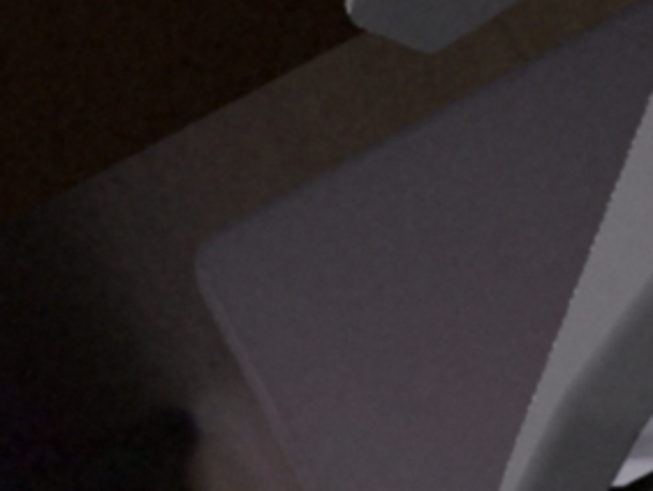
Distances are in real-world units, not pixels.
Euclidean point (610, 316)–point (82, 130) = 180 cm
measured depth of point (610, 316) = 38 cm
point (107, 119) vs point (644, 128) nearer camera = point (644, 128)
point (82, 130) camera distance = 217 cm
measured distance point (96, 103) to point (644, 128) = 177 cm
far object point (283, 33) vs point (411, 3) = point (283, 33)
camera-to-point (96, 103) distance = 214 cm
